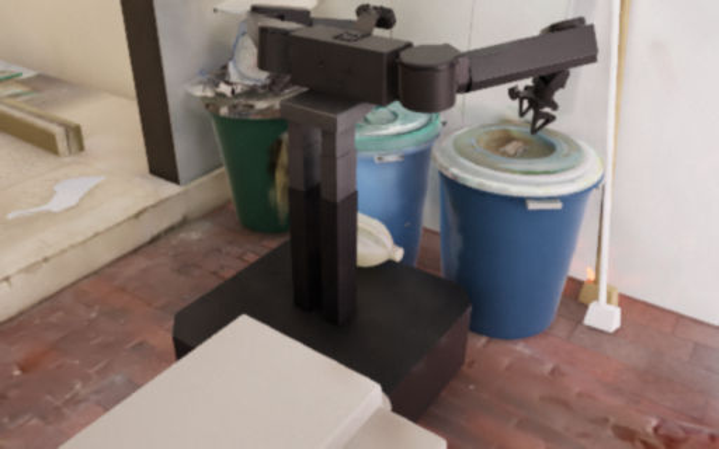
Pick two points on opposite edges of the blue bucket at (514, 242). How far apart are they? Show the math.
Actual span: about 38.0 cm
Edges: (441, 254), (574, 255)
Span in pixels = sqrt((574 - 441)^2 + (255 - 254)^2) = 133 px
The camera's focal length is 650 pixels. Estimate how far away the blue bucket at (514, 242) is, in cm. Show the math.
Depth = focal length * actual span / span in pixels = 650 * 38.0 / 133 = 185.7 cm
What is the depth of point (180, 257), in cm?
234.2
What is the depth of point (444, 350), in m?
1.647
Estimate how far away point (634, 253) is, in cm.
209.4
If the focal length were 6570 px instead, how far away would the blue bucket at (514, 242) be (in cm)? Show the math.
Depth = focal length * actual span / span in pixels = 6570 * 38.0 / 133 = 1877.1 cm
